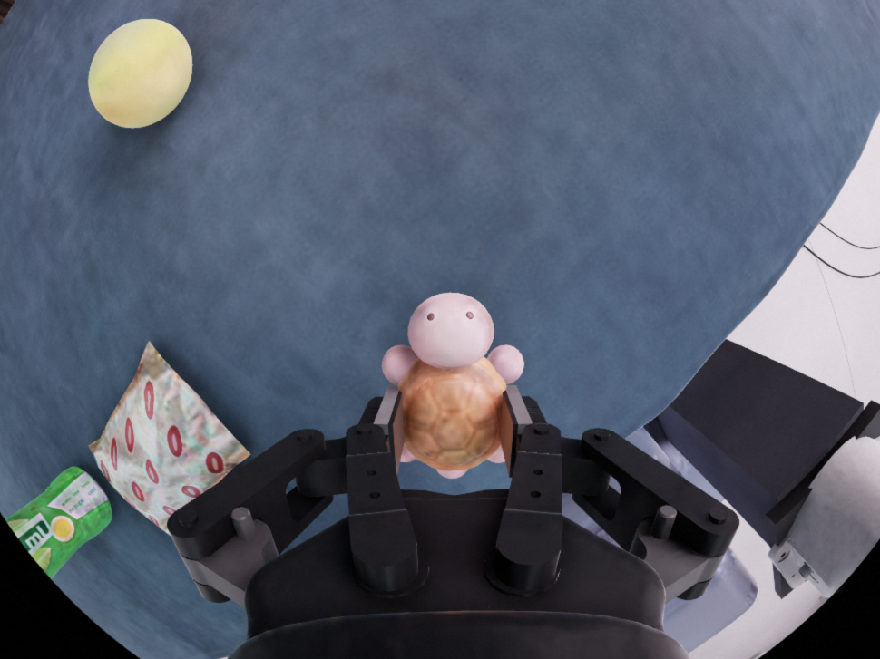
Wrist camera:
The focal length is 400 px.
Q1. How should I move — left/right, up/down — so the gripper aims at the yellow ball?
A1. Move 14.7 centimetres to the left and 16.2 centimetres up.

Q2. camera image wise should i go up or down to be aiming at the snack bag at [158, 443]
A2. Down, toward the snack bag.

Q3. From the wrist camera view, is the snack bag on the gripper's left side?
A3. Yes.

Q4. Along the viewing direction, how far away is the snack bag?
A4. 19.0 centimetres or so.

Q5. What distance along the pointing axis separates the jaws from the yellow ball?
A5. It's 0.5 centimetres.

